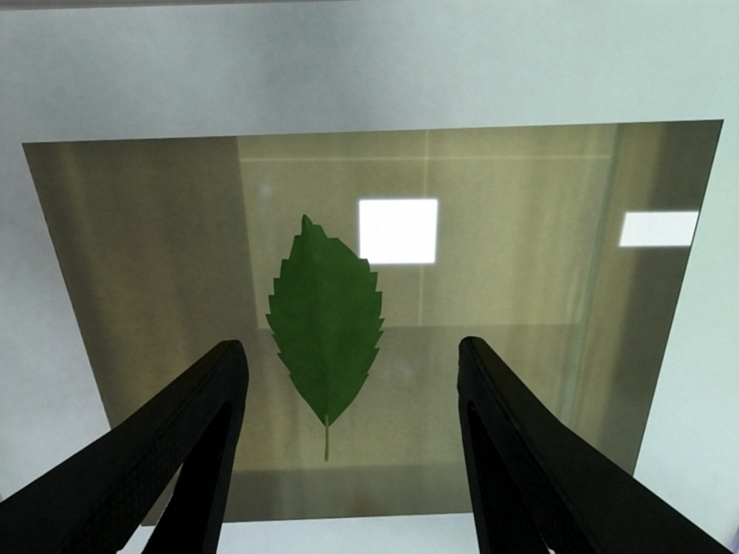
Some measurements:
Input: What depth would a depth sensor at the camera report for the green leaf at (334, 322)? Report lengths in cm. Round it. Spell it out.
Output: Twelve centimetres
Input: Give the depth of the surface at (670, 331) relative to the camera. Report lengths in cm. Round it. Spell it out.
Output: Thirteen centimetres
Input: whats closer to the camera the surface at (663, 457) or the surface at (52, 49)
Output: The surface at (52, 49)
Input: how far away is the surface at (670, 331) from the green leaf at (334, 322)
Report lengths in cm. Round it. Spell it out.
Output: Eleven centimetres
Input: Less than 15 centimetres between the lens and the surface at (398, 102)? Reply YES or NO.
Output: YES
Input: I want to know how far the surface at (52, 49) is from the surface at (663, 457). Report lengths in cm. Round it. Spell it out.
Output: Twenty-four centimetres
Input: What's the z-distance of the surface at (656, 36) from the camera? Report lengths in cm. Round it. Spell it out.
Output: Ten centimetres
